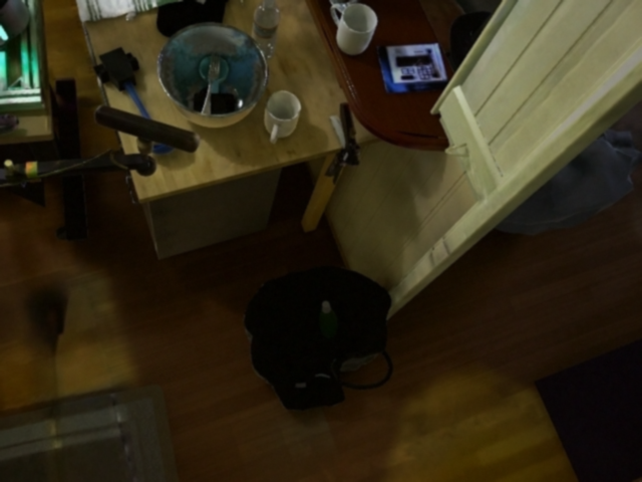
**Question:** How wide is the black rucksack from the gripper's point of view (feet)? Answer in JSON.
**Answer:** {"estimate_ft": 1.5}

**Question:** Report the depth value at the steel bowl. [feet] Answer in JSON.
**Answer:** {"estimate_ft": 5.4}

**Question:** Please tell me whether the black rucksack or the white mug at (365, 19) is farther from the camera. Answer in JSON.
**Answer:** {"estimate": "black rucksack"}

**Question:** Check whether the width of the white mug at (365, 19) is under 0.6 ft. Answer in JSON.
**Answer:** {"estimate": true}

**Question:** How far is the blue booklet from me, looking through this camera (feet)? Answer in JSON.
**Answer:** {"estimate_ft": 5.3}

